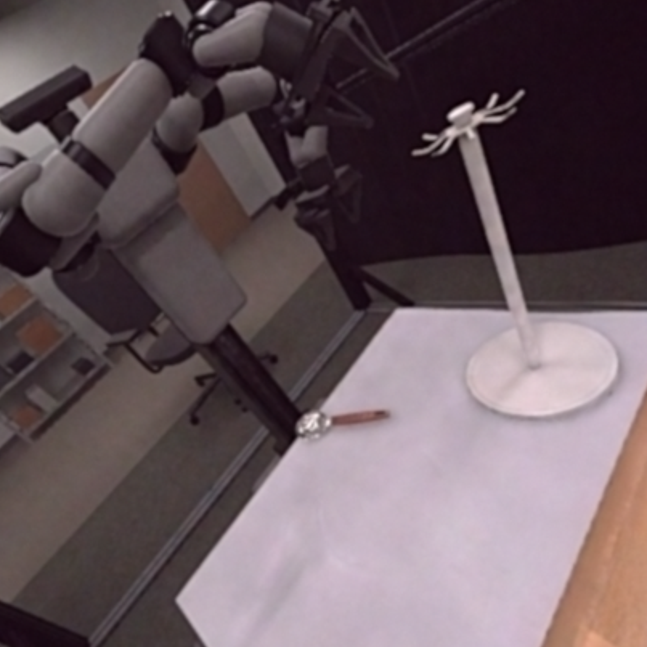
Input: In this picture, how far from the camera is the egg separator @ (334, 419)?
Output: Estimated at 0.783 m.
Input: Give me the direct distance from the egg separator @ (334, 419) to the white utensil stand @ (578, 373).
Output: Somewhere around 0.408 m.
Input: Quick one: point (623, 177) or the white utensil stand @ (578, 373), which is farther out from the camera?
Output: The farther one is point (623, 177).
